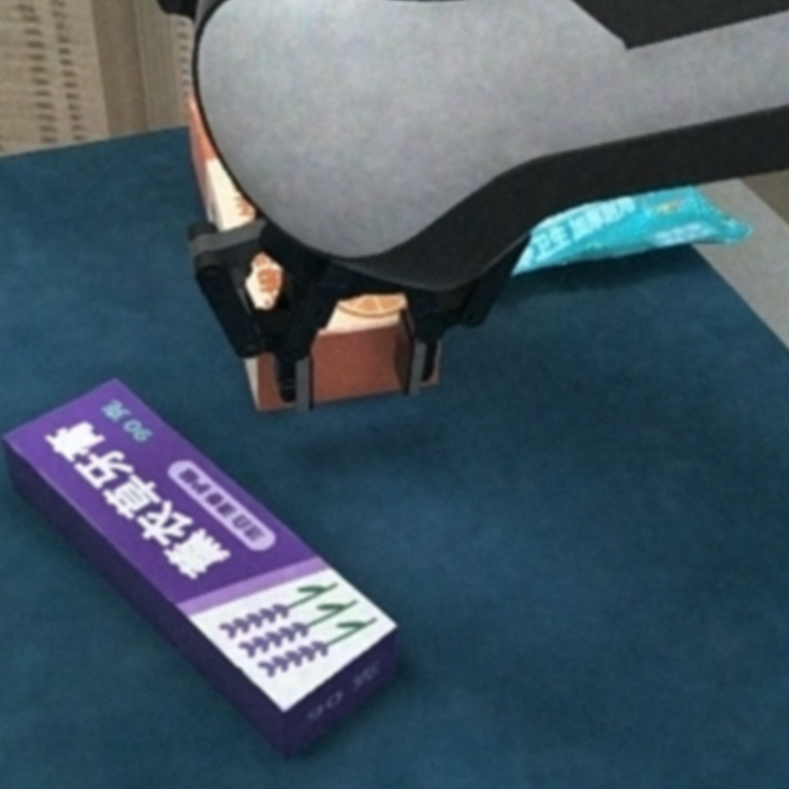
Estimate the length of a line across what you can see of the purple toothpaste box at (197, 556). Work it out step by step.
True size ≈ 6.2 cm
Opposite edges: (140, 615), (255, 498)
Size in pixels = √((255 - 140)² + (615 - 498)²) = 164 px
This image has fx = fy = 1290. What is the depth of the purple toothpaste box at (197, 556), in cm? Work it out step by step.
Depth = focal length × true size / size in pixels = 1290 × 6.2 / 164 = 48.8 cm
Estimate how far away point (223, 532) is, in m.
0.516
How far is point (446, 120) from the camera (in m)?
0.260
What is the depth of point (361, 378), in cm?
62.4
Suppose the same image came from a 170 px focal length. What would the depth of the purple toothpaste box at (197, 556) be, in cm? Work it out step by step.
Depth = focal length × true size / size in pixels = 170 × 6.2 / 164 = 6.4 cm
